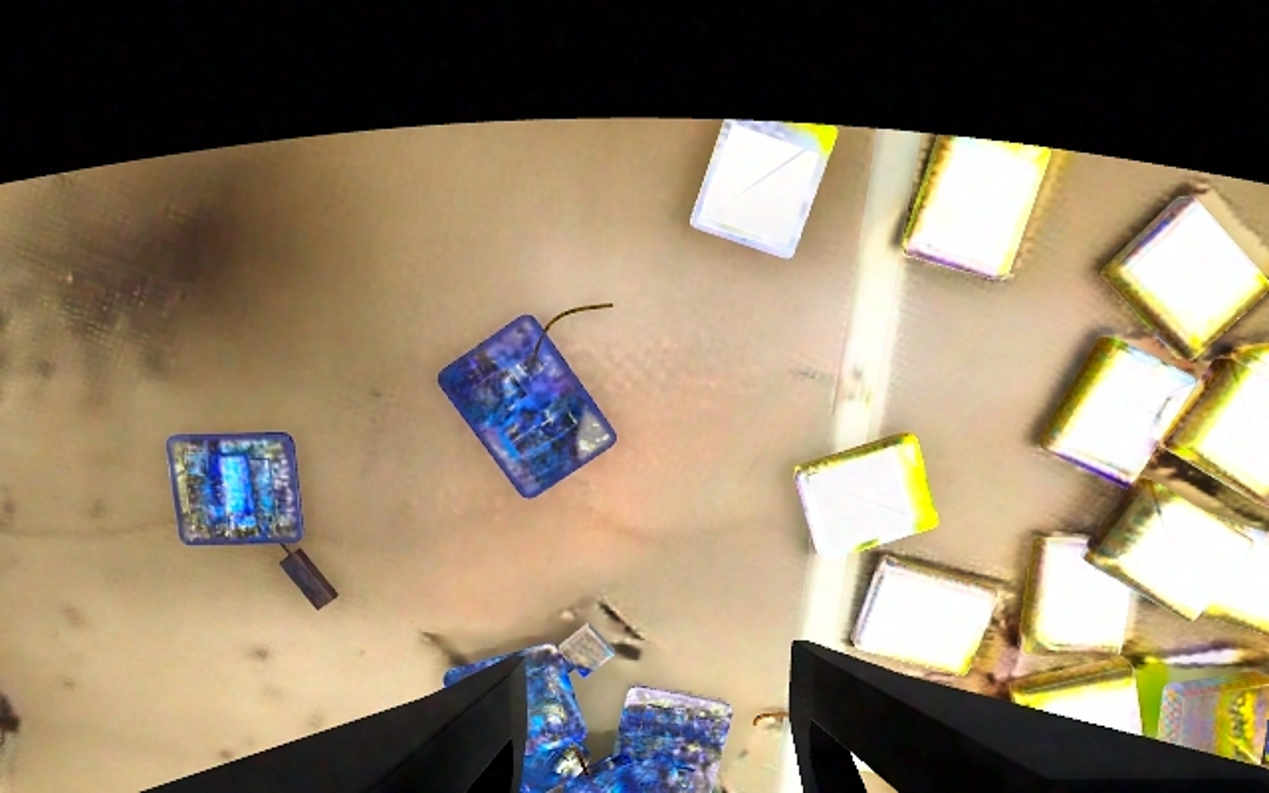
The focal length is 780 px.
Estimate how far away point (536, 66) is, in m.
0.021
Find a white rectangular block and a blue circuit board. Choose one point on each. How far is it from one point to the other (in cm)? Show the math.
White rectangular block: pixel (1095, 433), depth ~ 19.7 cm
Blue circuit board: pixel (232, 476), depth ~ 20.0 cm
Difference across the image ~ 22.0 cm
Depth difference = 20.0 - 19.7 = 0.3 cm
Straight-line distance = sqrt(difference across the image**2 + depth difference**2) = sqrt(22.0**2 + 0.3**2) = 22.0 cm
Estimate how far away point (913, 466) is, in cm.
19.8
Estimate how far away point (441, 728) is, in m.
0.080
